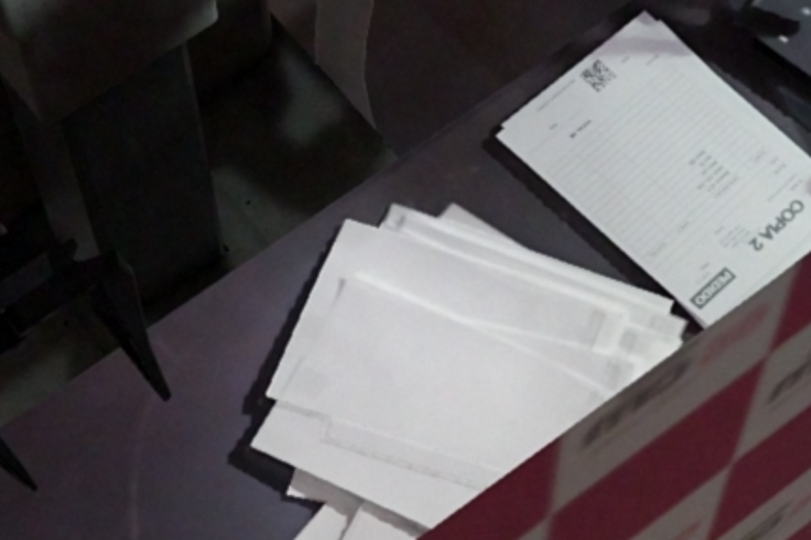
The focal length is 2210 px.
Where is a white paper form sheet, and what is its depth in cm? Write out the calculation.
Position in the image: (659, 207)
Edges: (569, 75), (777, 262)
Span in the image = sqrt((777 - 569)^2 + (262 - 75)^2) = 280 px
Actual span: about 19.7 cm
Depth = focal length * actual span / span in the image = 2210 * 19.7 / 280 = 155.5 cm
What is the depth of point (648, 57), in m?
1.526
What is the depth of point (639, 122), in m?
1.507
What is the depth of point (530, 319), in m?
1.448
